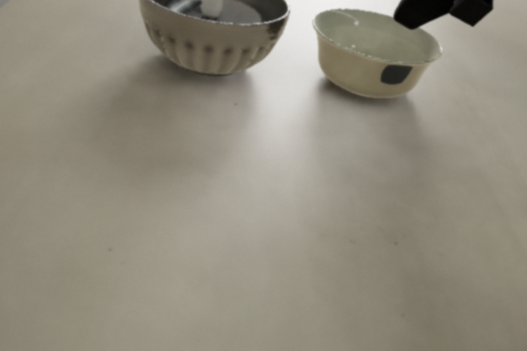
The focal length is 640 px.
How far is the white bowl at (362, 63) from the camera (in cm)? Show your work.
Physical size ≈ 10.6 cm
Opposite edges: (317, 42), (428, 67)
Size in the image = √((428 - 317)² + (67 - 42)²) = 114 px
Distance = focal length · physical size / size in the image = 640 · 10.6 / 114 = 59.5 cm
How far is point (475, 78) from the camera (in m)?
0.71
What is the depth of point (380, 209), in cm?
46.4
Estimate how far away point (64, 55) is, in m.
0.57
